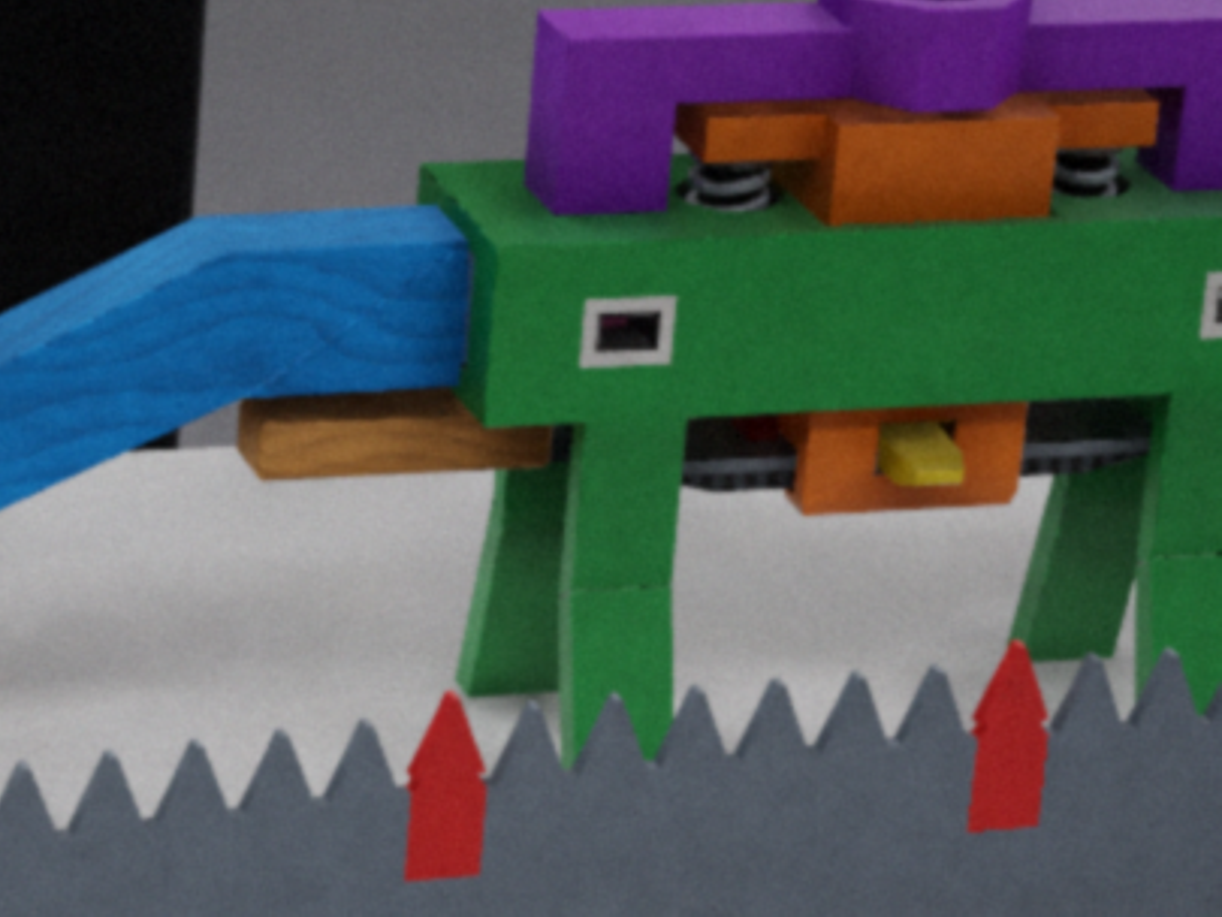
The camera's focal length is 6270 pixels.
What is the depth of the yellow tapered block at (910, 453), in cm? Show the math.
Physical size ≈ 1.4 cm
Edge pixels: (878, 453), (961, 453)
Size in pixels = 961 − 878 = 83 px
Distance from the camera = focal length × physical size ÷ size in pixels = 6270 × 1.4 ÷ 83 = 105.8 cm
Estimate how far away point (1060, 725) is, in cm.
91.4
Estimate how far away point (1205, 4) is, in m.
1.07
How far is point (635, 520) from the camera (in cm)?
104.8
